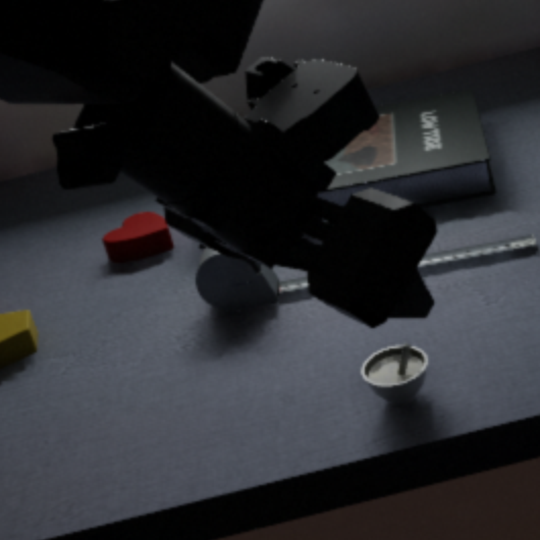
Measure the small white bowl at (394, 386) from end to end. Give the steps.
Real size: about 3.6 cm
Endpoints: (382, 397), (408, 344)
Apparent size = sqrt((408 - 382)^2 + (397 - 344)^2) = 59 px
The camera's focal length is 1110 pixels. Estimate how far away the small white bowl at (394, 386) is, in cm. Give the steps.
Distance = focal length * real size / apparent size = 1110 * 3.6 / 59 = 67.7 cm
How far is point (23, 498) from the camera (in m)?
0.67
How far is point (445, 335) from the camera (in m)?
0.74
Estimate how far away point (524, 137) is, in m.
1.00
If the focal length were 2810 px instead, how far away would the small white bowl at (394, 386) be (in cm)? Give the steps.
Distance = focal length * real size / apparent size = 2810 * 3.6 / 59 = 171.5 cm
